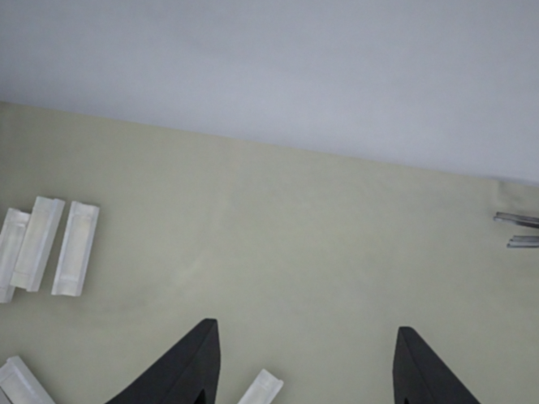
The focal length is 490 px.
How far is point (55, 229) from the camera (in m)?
0.164
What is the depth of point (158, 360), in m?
0.085
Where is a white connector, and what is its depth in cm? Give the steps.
Location: (67, 274)
Opposite edges: (66, 294), (86, 204)
Apparent size = sqrt((86 - 66)**2 + (294 - 204)**2) = 92 px
Real size ~ 3.0 cm
Depth = focal length * real size / apparent size = 490 * 3.0 / 92 = 16.0 cm
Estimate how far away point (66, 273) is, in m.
0.159
